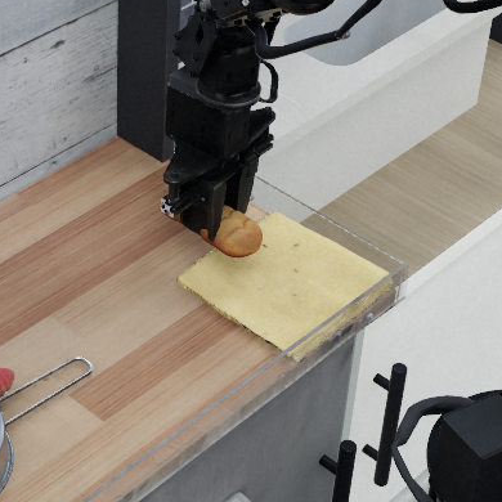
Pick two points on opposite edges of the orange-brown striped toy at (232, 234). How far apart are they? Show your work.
True span: about 2.8 cm
Opposite edges: (221, 252), (245, 215)
Span in pixels = sqrt((245 - 221)^2 + (252 - 215)^2) = 44 px
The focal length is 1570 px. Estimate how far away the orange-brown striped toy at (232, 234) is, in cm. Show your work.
Depth = focal length * true span / span in pixels = 1570 * 2.8 / 44 = 99.9 cm
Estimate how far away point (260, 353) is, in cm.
98.1
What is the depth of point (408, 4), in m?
1.381
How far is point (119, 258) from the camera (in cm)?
105.1
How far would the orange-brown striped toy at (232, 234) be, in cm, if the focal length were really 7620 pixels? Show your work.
Depth = focal length * true span / span in pixels = 7620 * 2.8 / 44 = 484.9 cm
